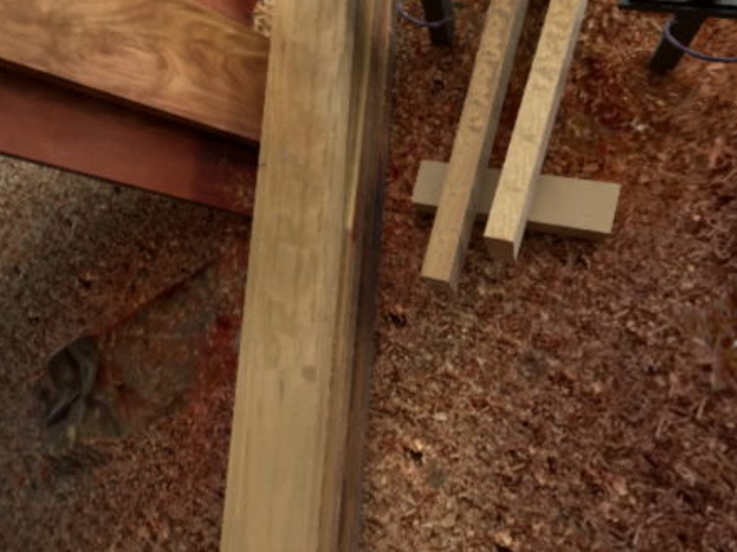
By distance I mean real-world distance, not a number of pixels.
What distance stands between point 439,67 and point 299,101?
1.207 feet

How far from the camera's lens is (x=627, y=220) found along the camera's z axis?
0.839m

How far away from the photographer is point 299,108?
814mm

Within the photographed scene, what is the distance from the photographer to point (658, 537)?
70.8 cm

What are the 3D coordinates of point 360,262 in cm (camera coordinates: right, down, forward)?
(-2.3, -2.9, 92.2)

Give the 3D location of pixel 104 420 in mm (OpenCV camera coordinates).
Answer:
(-661, 358, 1068)

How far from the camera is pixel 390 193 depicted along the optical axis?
0.992 m

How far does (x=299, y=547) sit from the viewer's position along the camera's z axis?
0.698 meters

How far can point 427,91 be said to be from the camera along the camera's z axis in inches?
39.45

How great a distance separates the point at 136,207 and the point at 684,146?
1252 millimetres

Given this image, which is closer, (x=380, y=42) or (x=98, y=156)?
(x=98, y=156)

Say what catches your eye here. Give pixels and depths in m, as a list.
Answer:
- block [583, 207]: 0.819 m
- wooden rail [467, 195]: 0.725 m
- light wide wooden plank [296, 331]: 0.753 m

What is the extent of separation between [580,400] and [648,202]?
374 millimetres

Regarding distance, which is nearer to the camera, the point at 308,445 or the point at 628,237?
the point at 308,445

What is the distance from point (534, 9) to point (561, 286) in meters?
0.592

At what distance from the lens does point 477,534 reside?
85.2cm

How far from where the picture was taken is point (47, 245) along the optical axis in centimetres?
126.2

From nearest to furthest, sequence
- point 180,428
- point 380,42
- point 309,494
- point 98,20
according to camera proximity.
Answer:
1. point 309,494
2. point 98,20
3. point 380,42
4. point 180,428
